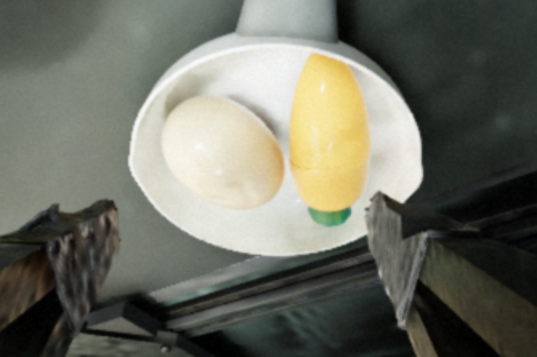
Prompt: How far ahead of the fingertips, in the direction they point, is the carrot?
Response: 5.6 cm

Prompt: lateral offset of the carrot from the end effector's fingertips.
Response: 3.6 cm to the right

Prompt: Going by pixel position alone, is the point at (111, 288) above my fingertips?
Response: No

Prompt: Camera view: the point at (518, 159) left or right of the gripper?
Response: Right

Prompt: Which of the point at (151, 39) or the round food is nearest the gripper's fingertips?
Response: The round food

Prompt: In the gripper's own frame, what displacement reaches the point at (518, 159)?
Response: 13.2 cm to the right, 4.1 cm down and 9.5 cm forward

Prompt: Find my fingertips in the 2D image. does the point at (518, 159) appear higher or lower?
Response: Higher

